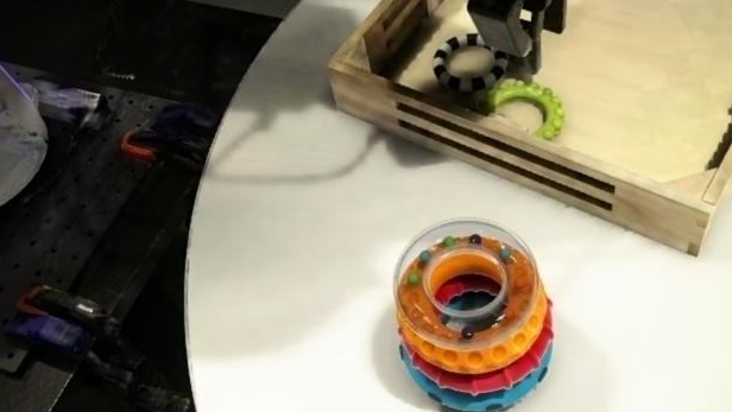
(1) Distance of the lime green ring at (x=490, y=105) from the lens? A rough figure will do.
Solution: 66 cm
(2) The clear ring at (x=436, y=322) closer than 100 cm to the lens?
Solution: yes
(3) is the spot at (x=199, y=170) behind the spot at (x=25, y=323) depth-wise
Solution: yes
